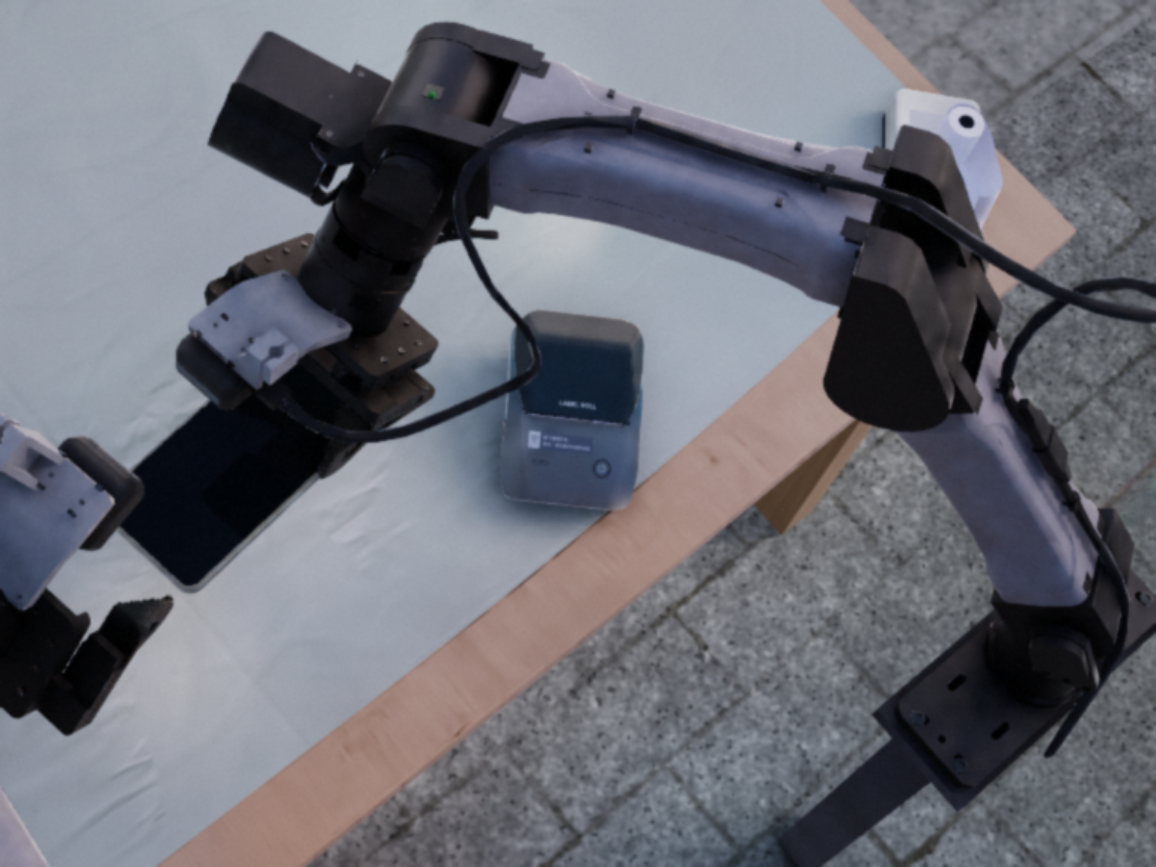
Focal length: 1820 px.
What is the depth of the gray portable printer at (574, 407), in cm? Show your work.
Real size ≈ 12.7 cm
Edges: (564, 505), (584, 314)
Size in pixels = sqrt((584 - 564)^2 + (505 - 314)^2) = 192 px
Depth = focal length * real size / size in pixels = 1820 * 12.7 / 192 = 120.4 cm
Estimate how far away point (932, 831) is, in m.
1.675
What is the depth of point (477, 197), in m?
0.880
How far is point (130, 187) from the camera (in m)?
1.233
